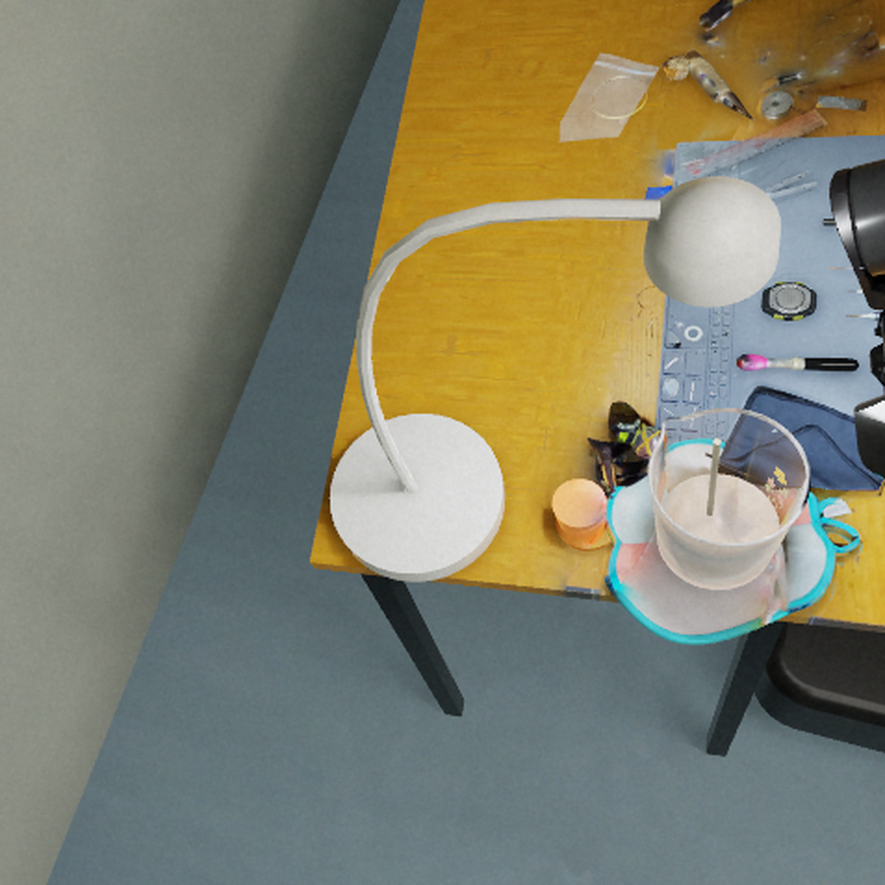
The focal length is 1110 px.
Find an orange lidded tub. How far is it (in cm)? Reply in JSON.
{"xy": [587, 524], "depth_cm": 100.5}
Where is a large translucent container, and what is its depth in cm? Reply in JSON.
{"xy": [769, 461], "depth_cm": 93.3}
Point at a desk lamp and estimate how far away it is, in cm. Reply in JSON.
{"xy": [414, 520], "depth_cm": 107.2}
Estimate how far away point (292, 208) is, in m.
2.224
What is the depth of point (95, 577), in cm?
181.7
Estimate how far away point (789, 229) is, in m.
1.127
